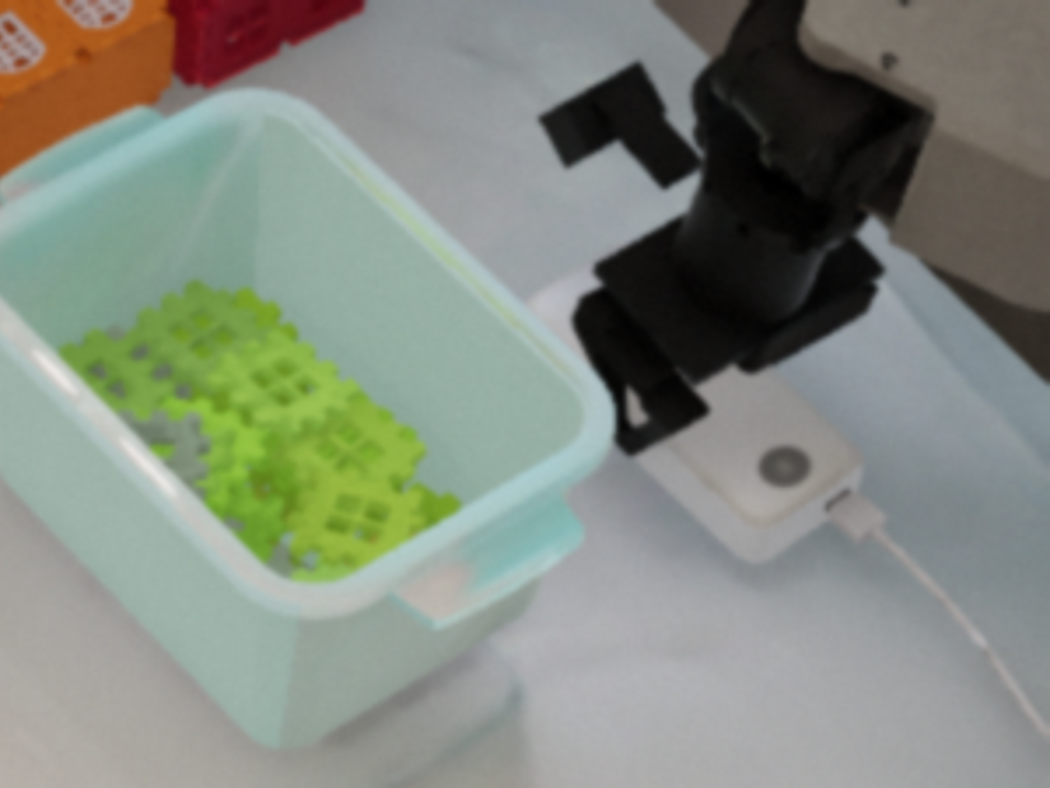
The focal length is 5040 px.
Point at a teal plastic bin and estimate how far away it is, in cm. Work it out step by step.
Position in the image: (253, 646)
Edge pixels: (30, 161), (498, 630)
Size in the image = √((498 - 30)² + (630 - 161)²) = 663 px
Real size ≈ 26.9 cm
Distance = focal length · real size / size in the image = 5040 · 26.9 / 663 = 204.5 cm
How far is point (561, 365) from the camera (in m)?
1.990
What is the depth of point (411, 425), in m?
2.101
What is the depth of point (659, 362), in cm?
202.5
